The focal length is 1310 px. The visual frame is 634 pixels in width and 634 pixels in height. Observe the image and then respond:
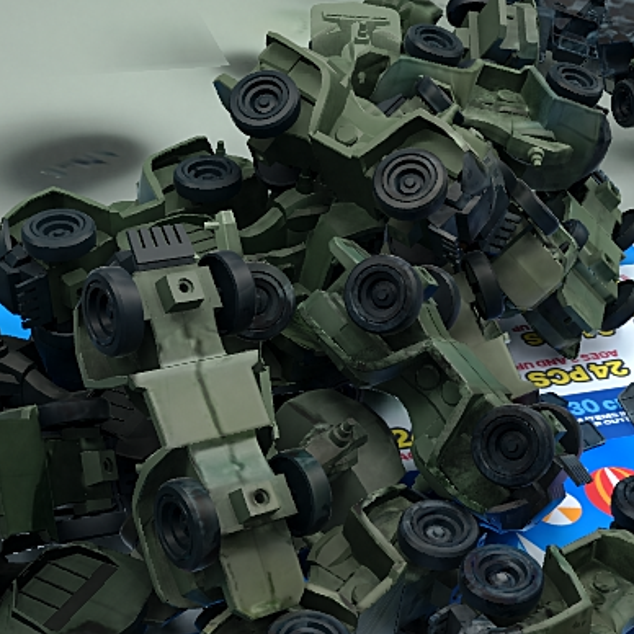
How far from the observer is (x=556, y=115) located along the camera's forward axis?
0.969m

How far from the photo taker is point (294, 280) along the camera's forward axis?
87.3 centimetres

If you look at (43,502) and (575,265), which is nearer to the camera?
(43,502)

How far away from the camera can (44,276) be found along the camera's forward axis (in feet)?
2.640

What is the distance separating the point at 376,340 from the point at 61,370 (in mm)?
242

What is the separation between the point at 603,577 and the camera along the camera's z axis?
0.711 metres

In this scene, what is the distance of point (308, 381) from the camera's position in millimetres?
852

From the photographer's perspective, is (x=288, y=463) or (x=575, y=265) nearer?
(x=288, y=463)

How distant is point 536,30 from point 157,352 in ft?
1.937

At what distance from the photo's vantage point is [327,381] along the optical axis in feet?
2.751

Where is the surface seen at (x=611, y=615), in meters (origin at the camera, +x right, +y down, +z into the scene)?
(0.159, 0.161, 0.695)

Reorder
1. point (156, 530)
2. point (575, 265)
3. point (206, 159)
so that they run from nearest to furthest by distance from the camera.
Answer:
point (156, 530)
point (206, 159)
point (575, 265)

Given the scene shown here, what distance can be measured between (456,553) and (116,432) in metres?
0.218

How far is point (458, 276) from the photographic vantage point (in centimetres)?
83.1

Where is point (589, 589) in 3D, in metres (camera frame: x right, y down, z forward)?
(0.149, 0.149, 0.705)

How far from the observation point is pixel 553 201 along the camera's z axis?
1.027m

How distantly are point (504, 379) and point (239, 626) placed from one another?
0.252 metres
